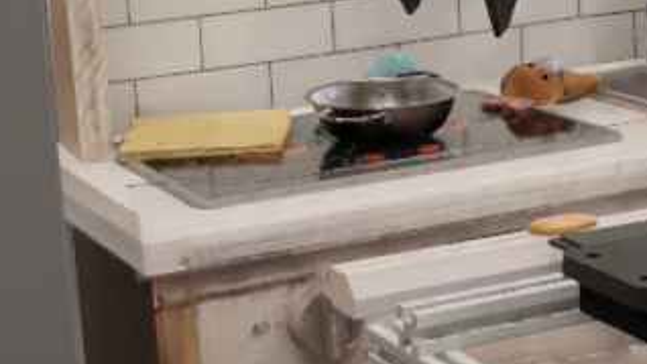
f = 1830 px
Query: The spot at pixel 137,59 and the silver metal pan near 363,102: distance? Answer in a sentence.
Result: The direct distance between the spot at pixel 137,59 and the silver metal pan near 363,102 works out to 15.9 centimeters.
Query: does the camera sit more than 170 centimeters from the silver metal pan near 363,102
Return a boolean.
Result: false
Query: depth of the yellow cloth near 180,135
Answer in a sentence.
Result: Seen from the camera, the yellow cloth near 180,135 lies at a depth of 116.3 centimeters.
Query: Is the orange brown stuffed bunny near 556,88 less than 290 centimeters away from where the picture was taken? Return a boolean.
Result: true
